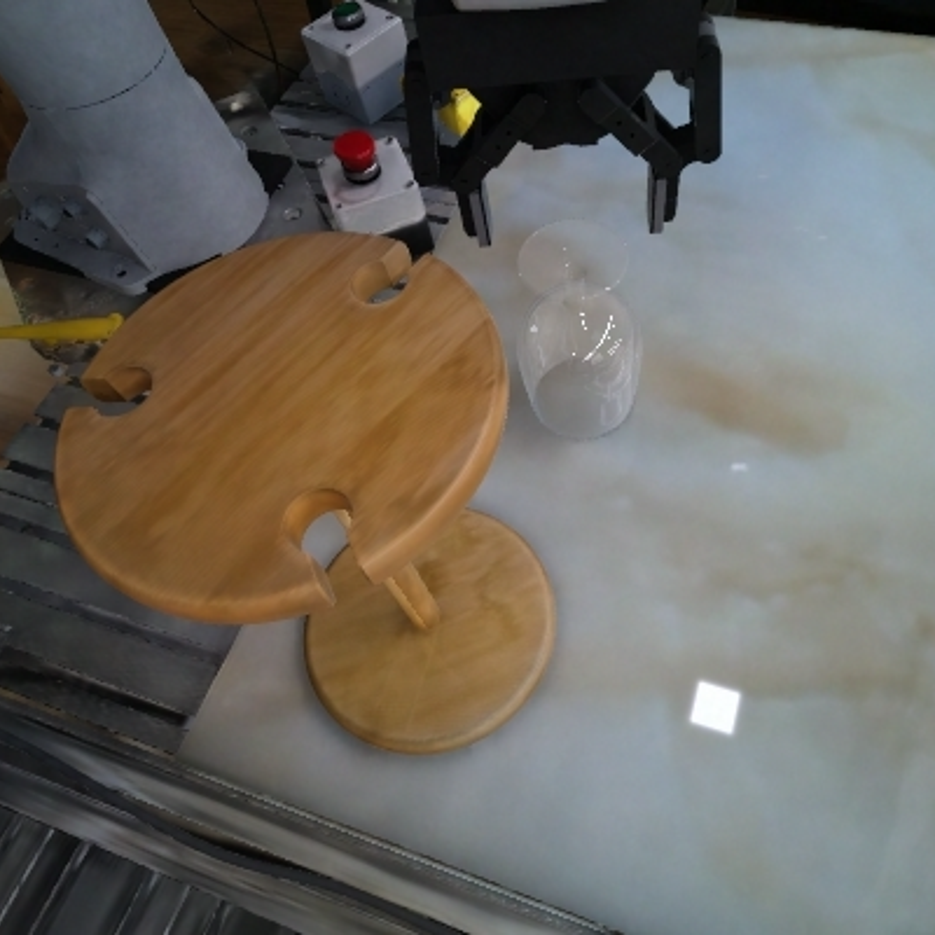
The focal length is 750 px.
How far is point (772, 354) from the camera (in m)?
0.554
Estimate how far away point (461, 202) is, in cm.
38.4
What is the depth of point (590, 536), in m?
0.493
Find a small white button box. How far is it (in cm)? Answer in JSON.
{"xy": [351, 71], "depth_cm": 68.2}
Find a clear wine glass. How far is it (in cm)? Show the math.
Position in the image: (562, 342)
Endpoints: (579, 217), (579, 438)
Span in the image = 438 - 217 = 221 px
Physical span ≈ 14.9 cm
Distance from the camera = focal length × physical span / span in the image = 750 × 14.9 / 221 = 50.6 cm
